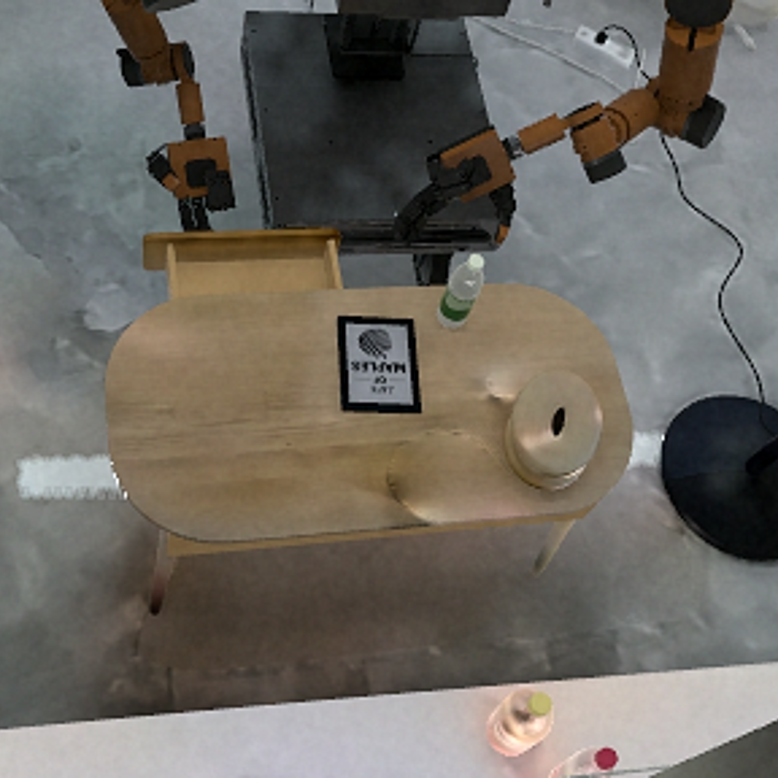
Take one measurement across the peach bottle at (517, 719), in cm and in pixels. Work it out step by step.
Actual span ~ 8.6 cm
Opposite edges: (501, 702), (539, 741)
Apparent span = sqrt((539 - 501)**2 + (741 - 702)**2) = 54 px
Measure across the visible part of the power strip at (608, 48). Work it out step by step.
Actual span ~ 18.2 cm
Opposite edges: (575, 32), (631, 59)
Apparent span = sqrt((631 - 575)**2 + (59 - 32)**2) = 62 px
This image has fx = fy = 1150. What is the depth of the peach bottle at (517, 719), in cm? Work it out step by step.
Depth = focal length * actual span / apparent span = 1150 * 8.6 / 54 = 183.1 cm
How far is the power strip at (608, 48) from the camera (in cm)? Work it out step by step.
Depth = focal length * actual span / apparent span = 1150 * 18.2 / 62 = 337.6 cm
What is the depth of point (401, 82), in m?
2.663
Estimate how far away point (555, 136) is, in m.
2.211
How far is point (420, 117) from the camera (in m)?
2.623
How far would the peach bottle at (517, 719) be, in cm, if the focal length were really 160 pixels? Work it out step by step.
Depth = focal length * actual span / apparent span = 160 * 8.6 / 54 = 25.5 cm
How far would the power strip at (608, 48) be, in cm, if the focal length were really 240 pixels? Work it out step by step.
Depth = focal length * actual span / apparent span = 240 * 18.2 / 62 = 70.5 cm
